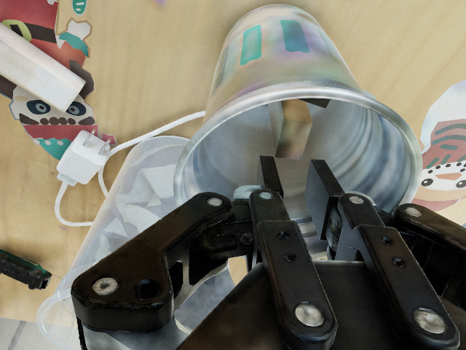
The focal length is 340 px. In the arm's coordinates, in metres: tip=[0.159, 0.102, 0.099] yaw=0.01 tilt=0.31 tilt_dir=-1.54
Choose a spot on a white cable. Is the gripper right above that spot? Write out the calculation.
White cable: pixel (171, 126)
Going straight down, the gripper lands at: (286, 157)
Error right in the image ≈ -0.072 m
Error up in the image ≈ -0.035 m (measured parallel to the ground, though from here the point appears above the landing spot)
Image right, in the arm's axes = (cos(yaw), sin(yaw)) = (cos(0.01), sin(0.01)) = (1.000, 0.010)
Image up, in the arm's axes = (-sin(yaw), cos(yaw)) = (-0.010, 1.000)
Move = error right × image right + error up × image up = -0.072 × (1.000, 0.010) + (-0.035) × (-0.010, 1.000) = (-0.072, -0.036) m
New position = tip + move = (0.159, 0.102) + (-0.072, -0.036) = (0.087, 0.066) m
Length of the move = √((-0.072)² + (-0.036)²) = 0.080 m
Lined up (within 0.02 m)? 0.080 ≥ 0.02, so no
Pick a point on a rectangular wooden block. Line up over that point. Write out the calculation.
Rectangular wooden block: pixel (17, 54)
Going straight down, the gripper lands at: (286, 157)
Error right in the image ≈ -0.162 m
Error up in the image ≈ 0.017 m
Image right, in the arm's axes = (cos(yaw), sin(yaw)) = (cos(0.01), sin(0.01)) = (1.000, 0.010)
Image up, in the arm's axes = (-sin(yaw), cos(yaw)) = (-0.010, 1.000)
Move = error right × image right + error up × image up = -0.162 × (1.000, 0.010) + 0.017 × (-0.010, 1.000) = (-0.162, 0.015) m
New position = tip + move = (0.159, 0.102) + (-0.162, 0.015) = (-0.003, 0.117) m
Length of the move = √((-0.162)² + 0.015²) = 0.163 m
Lined up before moving (within 0.02 m)? 0.163 ≥ 0.02, so no
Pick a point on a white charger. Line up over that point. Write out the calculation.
White charger: pixel (89, 152)
Going straight down, the gripper lands at: (286, 157)
Error right in the image ≈ -0.133 m
Error up in the image ≈ -0.056 m
Image right, in the arm's axes = (cos(yaw), sin(yaw)) = (cos(0.01), sin(0.01)) = (1.000, 0.010)
Image up, in the arm's axes = (-sin(yaw), cos(yaw)) = (-0.010, 1.000)
Move = error right × image right + error up × image up = -0.133 × (1.000, 0.010) + (-0.056) × (-0.010, 1.000) = (-0.132, -0.057) m
New position = tip + move = (0.159, 0.102) + (-0.132, -0.057) = (0.027, 0.045) m
Length of the move = √((-0.132)² + (-0.057)²) = 0.144 m
Lined up before moving (within 0.02 m)? 0.144 ≥ 0.02, so no
